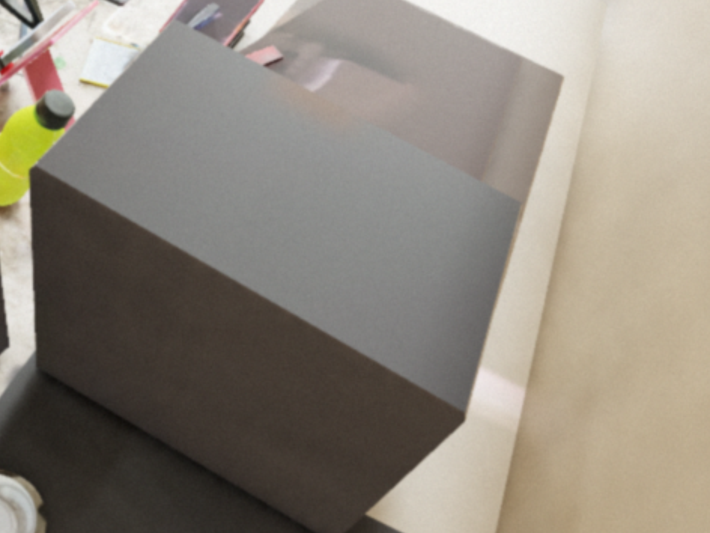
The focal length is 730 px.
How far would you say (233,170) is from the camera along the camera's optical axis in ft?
1.708

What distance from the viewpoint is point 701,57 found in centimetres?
84.4

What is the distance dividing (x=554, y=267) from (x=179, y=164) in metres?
0.617

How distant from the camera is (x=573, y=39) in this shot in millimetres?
1357

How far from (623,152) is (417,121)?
26.5cm

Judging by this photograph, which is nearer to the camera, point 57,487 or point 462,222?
point 462,222

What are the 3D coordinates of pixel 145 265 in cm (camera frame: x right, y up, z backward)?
(-14.4, 0.1, -49.1)

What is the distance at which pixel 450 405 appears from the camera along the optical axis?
46.5cm

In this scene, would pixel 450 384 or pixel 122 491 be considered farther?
pixel 122 491

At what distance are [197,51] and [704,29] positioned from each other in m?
0.613

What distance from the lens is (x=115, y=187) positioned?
1.570 ft

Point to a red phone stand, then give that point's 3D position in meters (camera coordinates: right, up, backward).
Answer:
[39, 82], at (-0.354, 0.207, -0.799)

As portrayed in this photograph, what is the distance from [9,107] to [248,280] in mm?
561

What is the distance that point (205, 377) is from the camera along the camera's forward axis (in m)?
0.563

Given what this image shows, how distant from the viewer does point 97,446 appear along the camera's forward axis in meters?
0.663

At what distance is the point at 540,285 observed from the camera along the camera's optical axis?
970 millimetres

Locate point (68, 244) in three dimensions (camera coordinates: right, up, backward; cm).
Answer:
(-20.6, 1.6, -51.2)

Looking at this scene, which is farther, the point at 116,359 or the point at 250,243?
the point at 116,359
